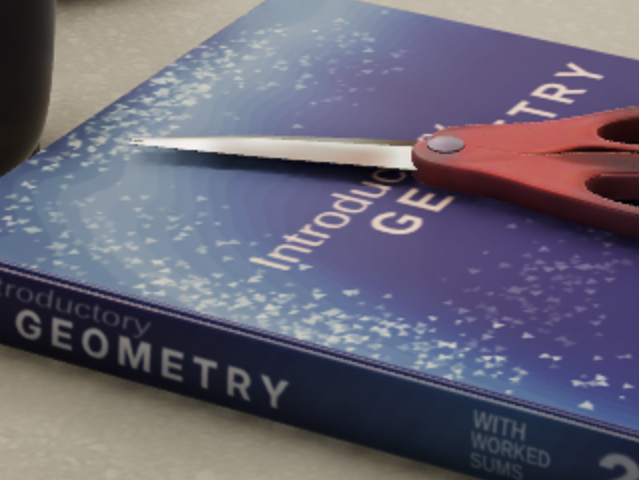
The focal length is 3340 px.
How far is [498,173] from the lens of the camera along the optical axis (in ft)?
2.980

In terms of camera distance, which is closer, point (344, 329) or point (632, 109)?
point (344, 329)

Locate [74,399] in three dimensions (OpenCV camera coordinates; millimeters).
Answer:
(-63, 41, 864)

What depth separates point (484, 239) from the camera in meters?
0.892

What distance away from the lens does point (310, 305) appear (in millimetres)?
859

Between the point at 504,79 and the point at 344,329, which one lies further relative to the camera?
the point at 504,79

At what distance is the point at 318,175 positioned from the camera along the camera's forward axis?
0.929 metres

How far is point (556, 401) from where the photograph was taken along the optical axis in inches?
32.03

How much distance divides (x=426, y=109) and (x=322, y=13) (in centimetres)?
7.8

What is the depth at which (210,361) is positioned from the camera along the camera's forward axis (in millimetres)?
852

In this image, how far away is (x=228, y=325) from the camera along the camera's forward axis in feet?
2.786

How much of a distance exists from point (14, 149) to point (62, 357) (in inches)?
4.21

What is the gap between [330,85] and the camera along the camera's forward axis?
0.983 meters

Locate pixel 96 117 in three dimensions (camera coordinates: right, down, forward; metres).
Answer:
(-0.064, -0.035, 0.965)

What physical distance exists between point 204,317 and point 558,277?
0.094m

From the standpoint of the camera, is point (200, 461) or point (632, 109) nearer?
point (200, 461)
